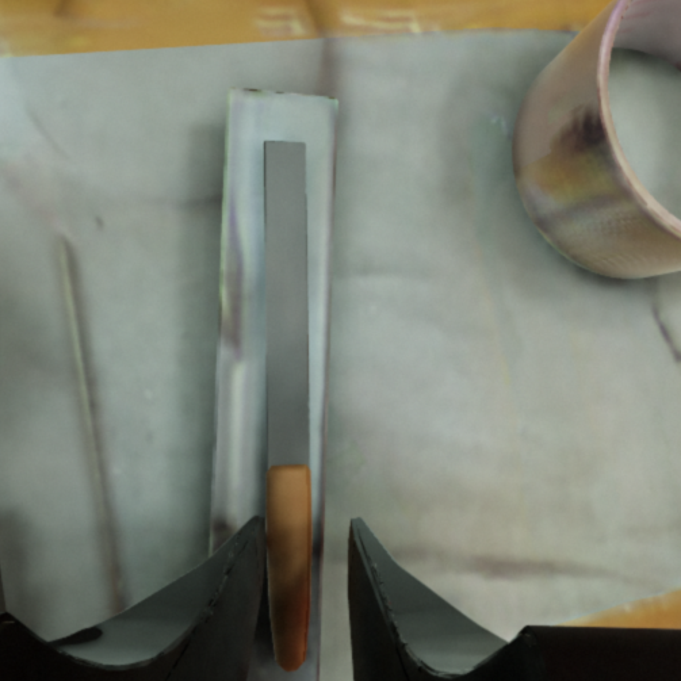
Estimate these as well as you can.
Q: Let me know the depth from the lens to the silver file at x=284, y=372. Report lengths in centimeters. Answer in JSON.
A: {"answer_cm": 15}
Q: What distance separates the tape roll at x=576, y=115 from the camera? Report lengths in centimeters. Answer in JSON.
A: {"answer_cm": 15}
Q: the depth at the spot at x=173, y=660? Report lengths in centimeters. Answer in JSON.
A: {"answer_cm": 7}
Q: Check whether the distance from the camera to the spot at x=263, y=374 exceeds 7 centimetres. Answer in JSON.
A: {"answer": true}
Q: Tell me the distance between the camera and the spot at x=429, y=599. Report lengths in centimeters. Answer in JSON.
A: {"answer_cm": 9}
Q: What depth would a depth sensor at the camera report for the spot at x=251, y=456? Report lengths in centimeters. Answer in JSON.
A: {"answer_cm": 15}
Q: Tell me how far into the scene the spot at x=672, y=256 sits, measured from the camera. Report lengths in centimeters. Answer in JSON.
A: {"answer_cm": 16}
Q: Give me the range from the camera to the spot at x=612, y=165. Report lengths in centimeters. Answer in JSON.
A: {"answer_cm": 14}
